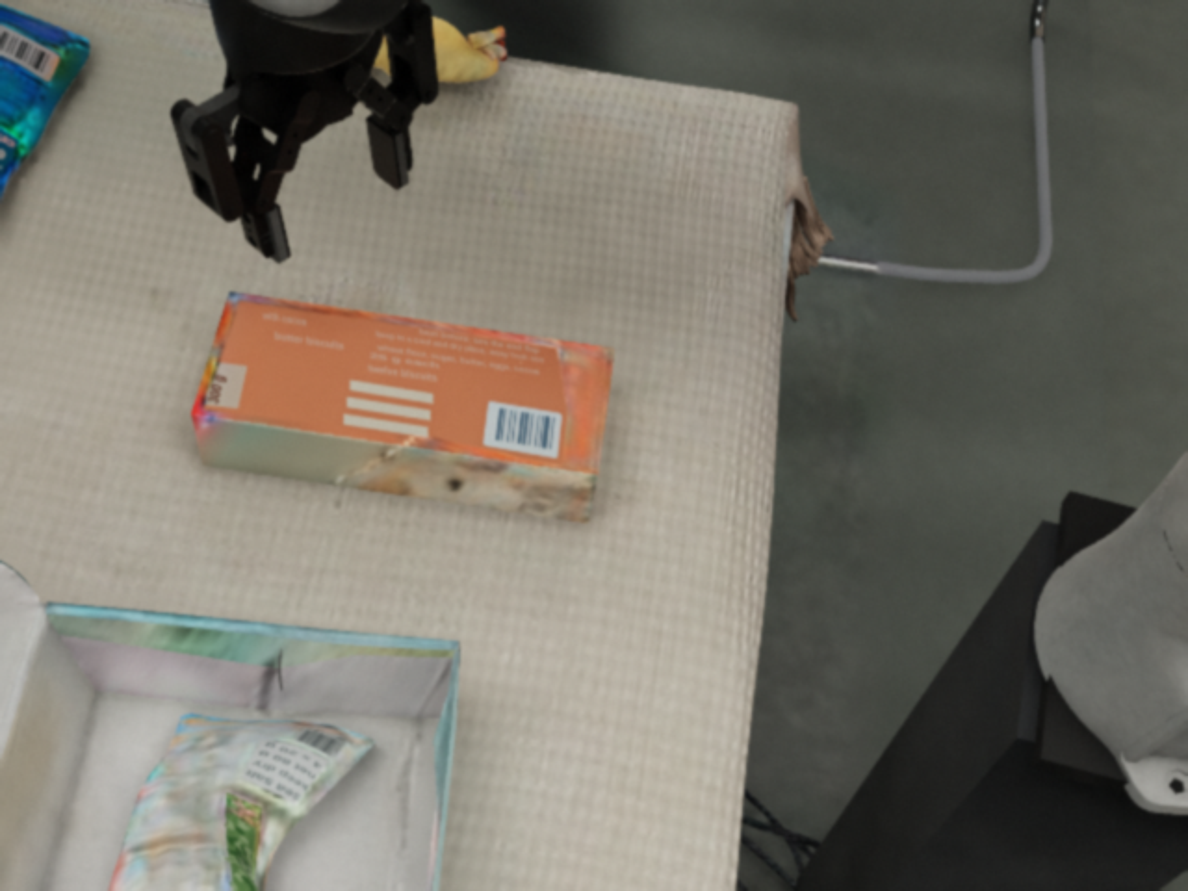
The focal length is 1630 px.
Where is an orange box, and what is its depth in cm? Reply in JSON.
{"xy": [433, 446], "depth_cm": 87.5}
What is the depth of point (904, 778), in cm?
116.3
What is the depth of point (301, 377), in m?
0.890
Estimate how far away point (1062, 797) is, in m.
0.930
